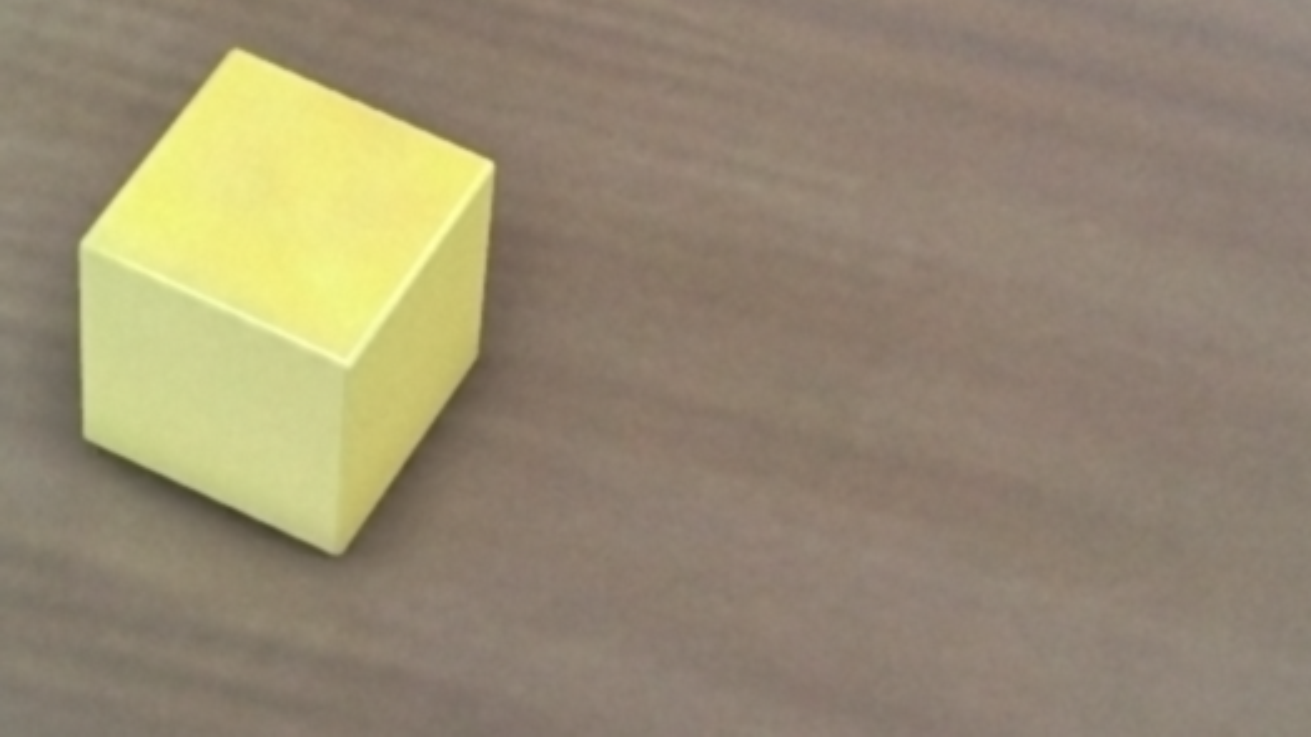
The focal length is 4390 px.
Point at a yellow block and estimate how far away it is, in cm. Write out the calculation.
Location: (261, 307)
Edges: (191, 488), (368, 106)
Size in pixels = sqrt((368 - 191)^2 + (488 - 106)^2) = 421 px
True size ≈ 4.1 cm
Depth = focal length * true size / size in pixels = 4390 * 4.1 / 421 = 42.8 cm
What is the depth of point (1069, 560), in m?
0.43
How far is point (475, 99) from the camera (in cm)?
46.3
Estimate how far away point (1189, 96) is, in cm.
47.5
